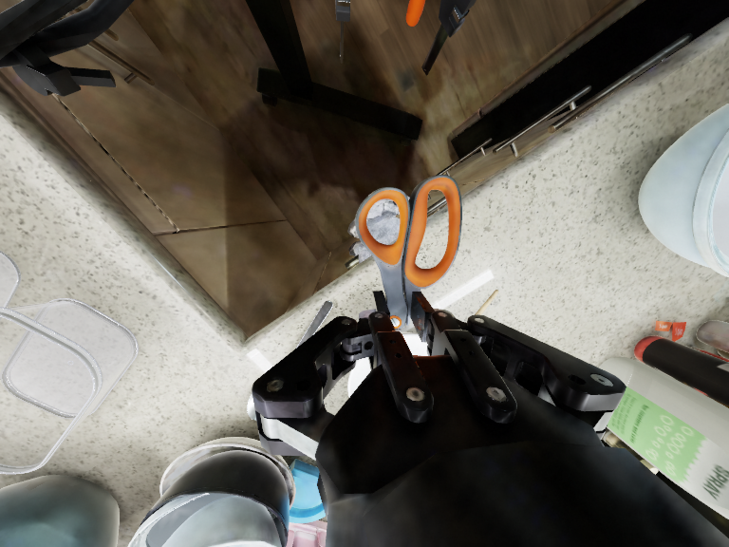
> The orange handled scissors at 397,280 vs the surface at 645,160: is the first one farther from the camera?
no
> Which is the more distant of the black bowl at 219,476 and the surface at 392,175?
the surface at 392,175
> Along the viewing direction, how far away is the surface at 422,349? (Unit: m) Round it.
0.28 m
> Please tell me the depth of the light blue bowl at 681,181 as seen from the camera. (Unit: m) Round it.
0.20 m
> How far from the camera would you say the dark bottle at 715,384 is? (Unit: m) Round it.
0.25 m
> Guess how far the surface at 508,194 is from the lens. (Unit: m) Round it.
0.25 m
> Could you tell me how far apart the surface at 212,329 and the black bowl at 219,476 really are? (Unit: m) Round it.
0.17 m
